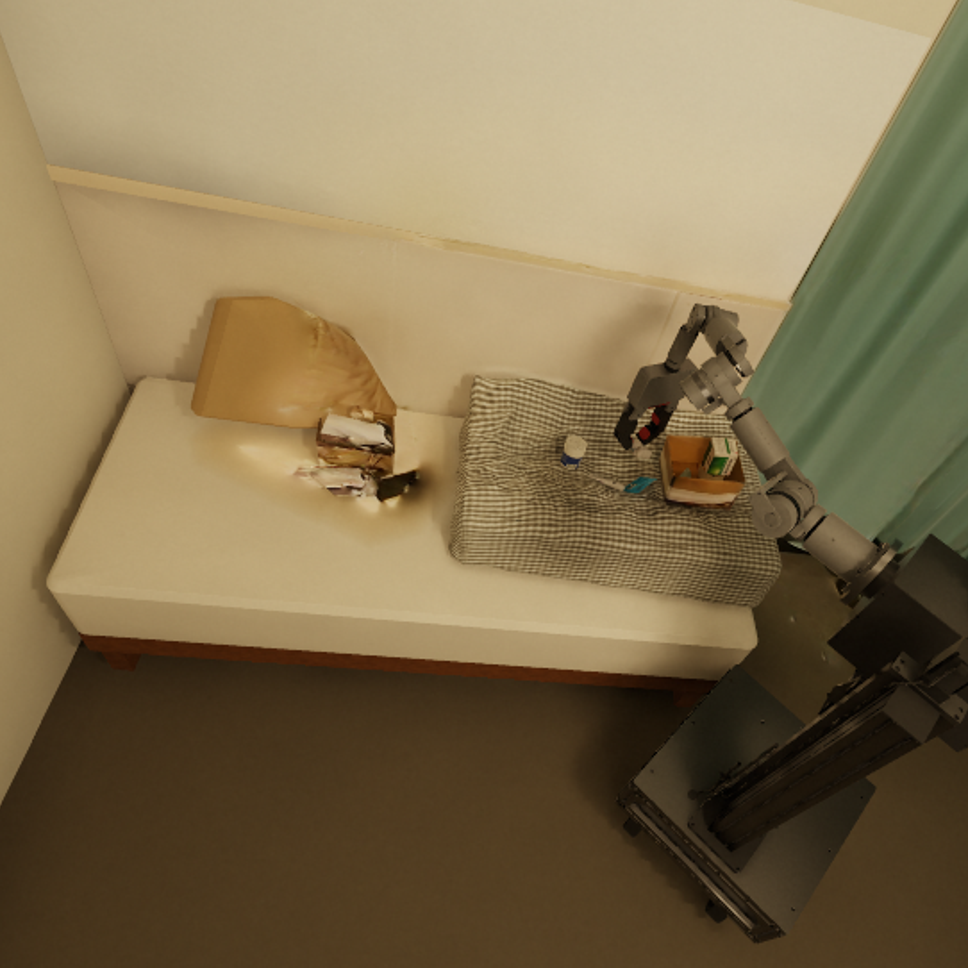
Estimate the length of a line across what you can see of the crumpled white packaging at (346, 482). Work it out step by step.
Actual span ≈ 17.7 cm
Opposite edges: (316, 479), (378, 487)
Apparent span = √((378 − 316)² + (487 − 479)²) = 63 px
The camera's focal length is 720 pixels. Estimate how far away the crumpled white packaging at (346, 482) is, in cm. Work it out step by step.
Depth = focal length × actual span / apparent span = 720 × 17.7 / 63 = 202.3 cm
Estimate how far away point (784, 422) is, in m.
2.57
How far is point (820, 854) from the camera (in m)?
1.89
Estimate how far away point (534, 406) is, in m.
2.18
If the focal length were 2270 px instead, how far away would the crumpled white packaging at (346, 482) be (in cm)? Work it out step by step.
Depth = focal length × actual span / apparent span = 2270 × 17.7 / 63 = 637.8 cm
